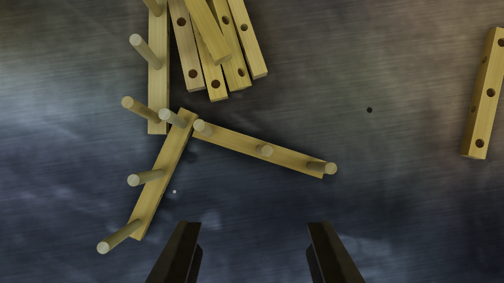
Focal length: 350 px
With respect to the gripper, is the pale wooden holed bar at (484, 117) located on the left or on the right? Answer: right
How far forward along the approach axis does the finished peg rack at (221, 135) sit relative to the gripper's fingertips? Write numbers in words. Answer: one hundred sixty-five millimetres
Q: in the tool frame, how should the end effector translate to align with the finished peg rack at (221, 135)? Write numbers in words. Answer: thirty-one millimetres to the left; fourteen millimetres up
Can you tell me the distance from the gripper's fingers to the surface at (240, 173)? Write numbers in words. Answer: one hundred seventy-one millimetres
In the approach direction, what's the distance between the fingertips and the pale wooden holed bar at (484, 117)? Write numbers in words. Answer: one hundred seventy-eight millimetres
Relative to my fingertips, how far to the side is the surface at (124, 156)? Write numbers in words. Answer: one hundred thirty-one millimetres to the left
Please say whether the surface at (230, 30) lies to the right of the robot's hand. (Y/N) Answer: N
